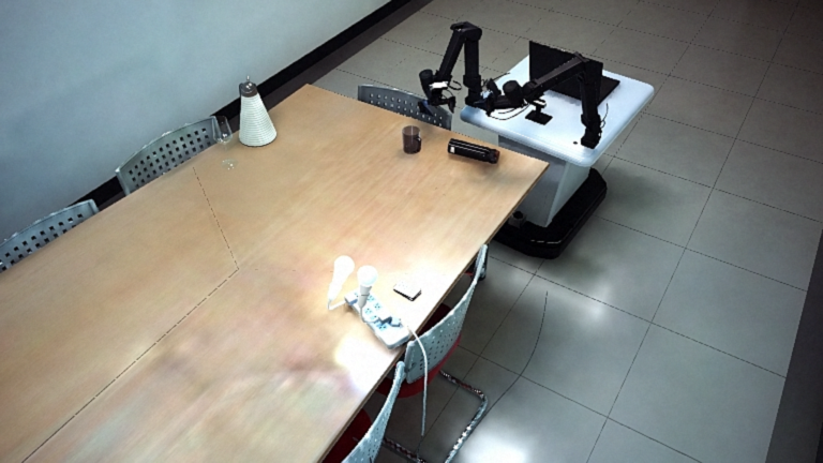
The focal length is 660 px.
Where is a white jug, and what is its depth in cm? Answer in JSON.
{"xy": [252, 104], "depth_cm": 281.5}
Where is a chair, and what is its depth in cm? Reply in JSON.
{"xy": [435, 334], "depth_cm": 210.5}
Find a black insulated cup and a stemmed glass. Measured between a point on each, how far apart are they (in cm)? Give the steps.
Black insulated cup: pixel (474, 149), depth: about 278.4 cm
Stemmed glass: pixel (220, 128), depth: about 265.8 cm
Difference in the image plane: about 104.0 cm
Depth difference = 278.4 - 265.8 = 12.6 cm
Distance = sqrt(difference in the image plane^2 + depth difference^2) = sqrt(104.0^2 + 12.6^2) = 104.8 cm
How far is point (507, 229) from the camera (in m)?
3.468
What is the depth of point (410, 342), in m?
2.028
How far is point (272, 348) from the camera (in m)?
2.085
